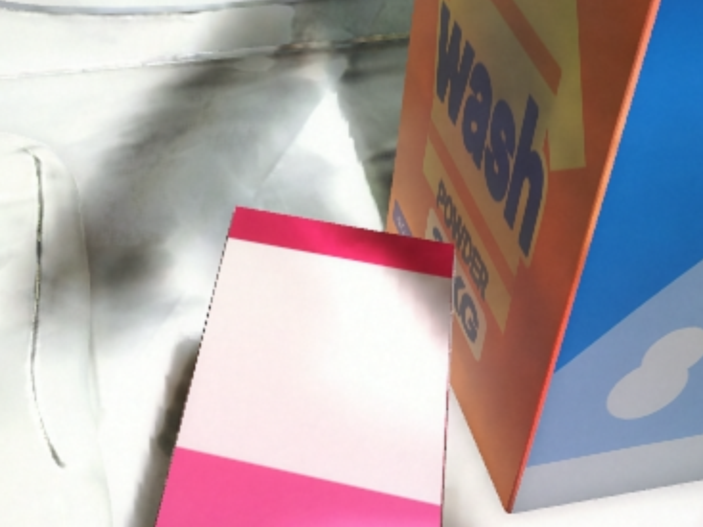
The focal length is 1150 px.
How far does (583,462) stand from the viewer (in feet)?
1.336

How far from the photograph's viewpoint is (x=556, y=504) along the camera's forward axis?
42.3 centimetres

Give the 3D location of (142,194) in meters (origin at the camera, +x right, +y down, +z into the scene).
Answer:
(-0.098, -0.032, 0.536)

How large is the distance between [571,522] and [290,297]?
0.578ft

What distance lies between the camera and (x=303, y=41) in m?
0.622

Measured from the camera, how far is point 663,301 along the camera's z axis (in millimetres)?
355

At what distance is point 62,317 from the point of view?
0.469m

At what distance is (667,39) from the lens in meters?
0.284

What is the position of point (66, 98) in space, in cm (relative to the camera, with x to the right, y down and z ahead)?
(-14.8, -8.5, 58.7)

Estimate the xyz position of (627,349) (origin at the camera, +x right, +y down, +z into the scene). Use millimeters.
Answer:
(85, 27, 368)

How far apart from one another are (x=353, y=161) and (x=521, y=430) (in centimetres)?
20.3

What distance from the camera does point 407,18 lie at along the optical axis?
62.9 cm

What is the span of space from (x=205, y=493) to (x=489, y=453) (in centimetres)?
19.3

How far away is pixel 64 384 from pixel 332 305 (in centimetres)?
18.7

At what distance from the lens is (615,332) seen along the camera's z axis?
1.181ft

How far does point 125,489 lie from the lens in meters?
0.420
